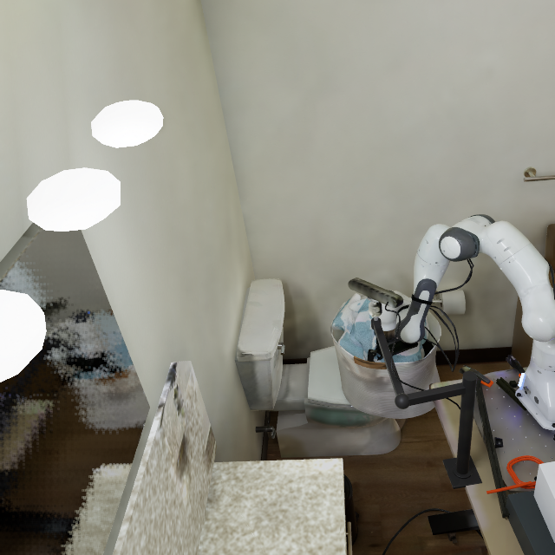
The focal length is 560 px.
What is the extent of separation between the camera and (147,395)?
1.271 meters

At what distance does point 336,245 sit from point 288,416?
0.840 m

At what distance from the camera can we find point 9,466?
0.718 m

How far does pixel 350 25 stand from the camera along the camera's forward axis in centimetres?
210.0

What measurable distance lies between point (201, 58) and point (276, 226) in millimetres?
859

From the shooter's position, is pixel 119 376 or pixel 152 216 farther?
pixel 152 216

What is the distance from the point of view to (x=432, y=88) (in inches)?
87.26

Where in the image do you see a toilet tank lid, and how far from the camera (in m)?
(269, 297), 2.426 m

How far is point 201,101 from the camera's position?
197.8 cm

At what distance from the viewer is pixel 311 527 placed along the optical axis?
151.8cm

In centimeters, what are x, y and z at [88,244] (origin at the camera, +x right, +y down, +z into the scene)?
(-34.8, -6.0, 103.7)

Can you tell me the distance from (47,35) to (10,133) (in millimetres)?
232

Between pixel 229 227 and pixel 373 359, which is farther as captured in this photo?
pixel 229 227

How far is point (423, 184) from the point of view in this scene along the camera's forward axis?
96.69 inches

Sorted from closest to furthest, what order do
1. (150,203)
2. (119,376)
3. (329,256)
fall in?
(119,376)
(150,203)
(329,256)

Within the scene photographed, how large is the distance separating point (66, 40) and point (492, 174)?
1914mm

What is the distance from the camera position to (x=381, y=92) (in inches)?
88.05

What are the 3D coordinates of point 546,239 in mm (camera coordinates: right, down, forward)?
(1213, -170, 2532)
